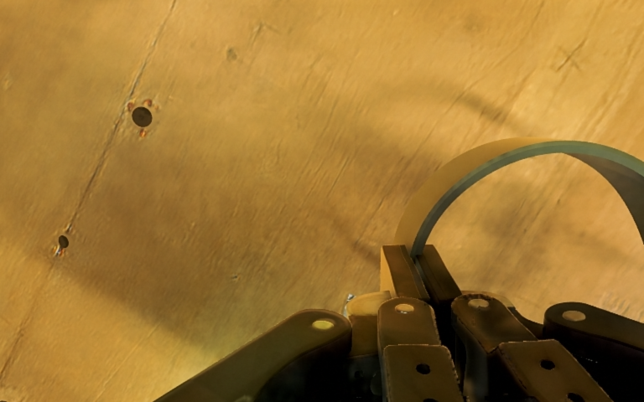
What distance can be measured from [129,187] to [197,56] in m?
0.067

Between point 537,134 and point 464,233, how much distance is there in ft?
0.175

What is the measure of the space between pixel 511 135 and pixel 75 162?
7.74 inches

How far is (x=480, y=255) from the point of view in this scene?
26.7 centimetres

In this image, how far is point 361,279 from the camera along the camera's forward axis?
10.66 inches

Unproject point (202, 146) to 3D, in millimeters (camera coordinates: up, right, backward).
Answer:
(25, -54, -268)

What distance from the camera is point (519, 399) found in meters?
0.097

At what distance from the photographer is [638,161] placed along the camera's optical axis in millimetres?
153

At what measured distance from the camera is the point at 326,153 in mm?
265

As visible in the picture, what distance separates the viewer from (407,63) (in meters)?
0.258

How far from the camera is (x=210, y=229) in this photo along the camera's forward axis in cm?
27.2

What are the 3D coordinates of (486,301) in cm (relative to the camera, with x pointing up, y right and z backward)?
(-2.2, 3.6, -13.0)

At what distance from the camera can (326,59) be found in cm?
26.0

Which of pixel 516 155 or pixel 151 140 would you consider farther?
pixel 151 140

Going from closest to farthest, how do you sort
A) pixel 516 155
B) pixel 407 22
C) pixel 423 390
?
pixel 423 390 → pixel 516 155 → pixel 407 22

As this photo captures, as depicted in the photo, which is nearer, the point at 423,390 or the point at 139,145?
the point at 423,390

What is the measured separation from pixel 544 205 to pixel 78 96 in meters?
0.214
